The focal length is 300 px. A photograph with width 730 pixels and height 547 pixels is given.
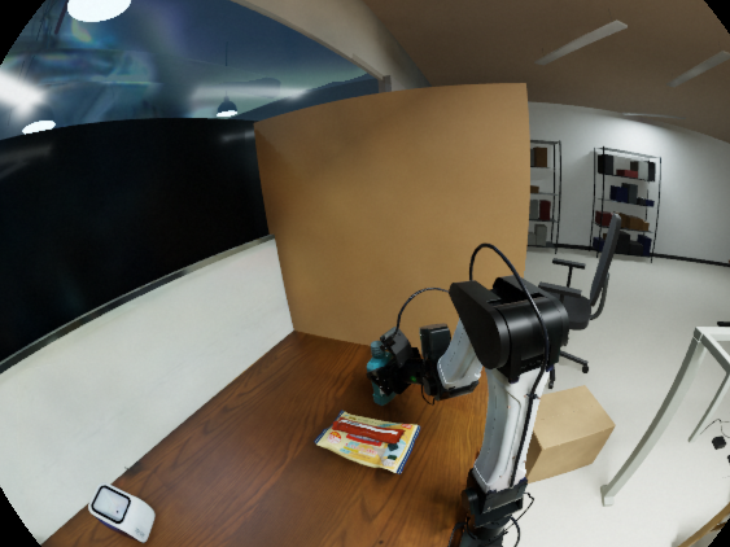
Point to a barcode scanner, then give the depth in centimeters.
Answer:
(135,508), 32.3 centimeters

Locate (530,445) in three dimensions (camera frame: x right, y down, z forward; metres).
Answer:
(0.713, 0.745, 0.989)

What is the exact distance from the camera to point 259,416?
0.69m

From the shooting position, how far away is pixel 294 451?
22.93 inches

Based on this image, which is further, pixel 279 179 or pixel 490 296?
pixel 279 179

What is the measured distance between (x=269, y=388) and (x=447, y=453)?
535mm

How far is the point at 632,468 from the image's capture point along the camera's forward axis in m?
0.65

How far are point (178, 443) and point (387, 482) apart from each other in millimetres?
533

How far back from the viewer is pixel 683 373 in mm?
504

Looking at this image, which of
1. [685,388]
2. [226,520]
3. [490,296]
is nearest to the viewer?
[490,296]

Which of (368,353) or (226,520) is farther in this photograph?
(368,353)

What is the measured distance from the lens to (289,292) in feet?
3.51

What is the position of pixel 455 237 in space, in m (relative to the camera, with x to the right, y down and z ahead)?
(0.237, -0.094, 0.745)

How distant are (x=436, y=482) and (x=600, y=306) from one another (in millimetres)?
1686

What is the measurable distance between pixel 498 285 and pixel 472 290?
7.6cm

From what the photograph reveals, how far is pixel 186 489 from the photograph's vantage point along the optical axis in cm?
44.6

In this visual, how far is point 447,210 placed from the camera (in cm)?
72.8

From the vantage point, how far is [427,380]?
18.91 inches
